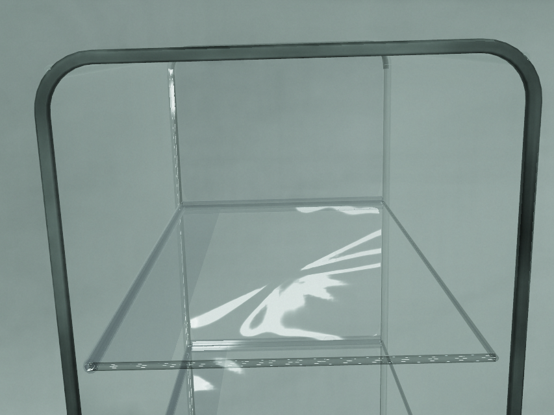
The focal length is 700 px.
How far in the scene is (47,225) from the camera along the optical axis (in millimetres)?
87

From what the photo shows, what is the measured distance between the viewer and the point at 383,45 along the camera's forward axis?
8.2 cm

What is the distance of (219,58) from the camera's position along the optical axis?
8.2 cm

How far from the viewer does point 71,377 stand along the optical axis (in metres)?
0.092

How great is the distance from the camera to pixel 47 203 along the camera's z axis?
0.284ft

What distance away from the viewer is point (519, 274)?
0.089 metres

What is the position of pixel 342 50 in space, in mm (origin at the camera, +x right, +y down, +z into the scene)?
(8, -18, 82)

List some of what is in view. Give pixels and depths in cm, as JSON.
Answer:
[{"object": "clear plastic pen holder", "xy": [271, 128], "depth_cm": 18.5}]

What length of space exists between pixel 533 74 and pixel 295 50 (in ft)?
0.093

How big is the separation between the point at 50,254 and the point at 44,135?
1.5cm

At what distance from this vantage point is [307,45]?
0.082 meters

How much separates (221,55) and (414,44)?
0.89 inches

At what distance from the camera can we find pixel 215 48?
0.082m

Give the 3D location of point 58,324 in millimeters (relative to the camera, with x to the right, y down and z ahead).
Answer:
(-28, 15, 91)

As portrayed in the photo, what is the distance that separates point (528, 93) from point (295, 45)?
29 millimetres
